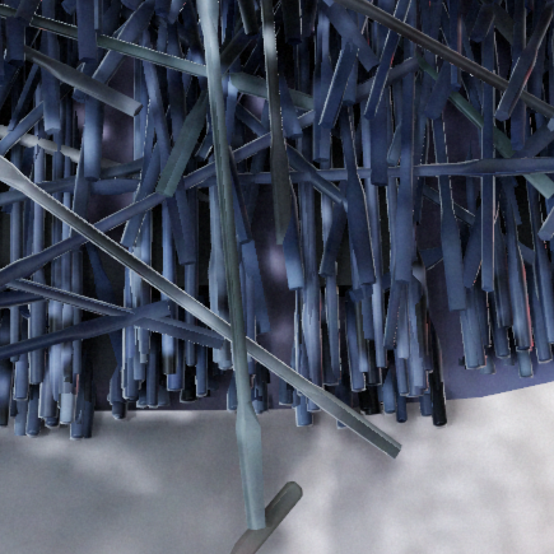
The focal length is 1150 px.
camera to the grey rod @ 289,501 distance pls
Approximately 230 millimetres.
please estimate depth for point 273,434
Approximately 243 millimetres.
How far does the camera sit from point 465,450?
Approximately 240 millimetres.
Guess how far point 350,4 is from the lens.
Approximately 241 millimetres.
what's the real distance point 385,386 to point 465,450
Approximately 22 millimetres.
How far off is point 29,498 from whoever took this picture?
Approximately 235 millimetres.
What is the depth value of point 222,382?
Approximately 248 millimetres.
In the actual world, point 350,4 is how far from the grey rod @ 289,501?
Approximately 103 millimetres.
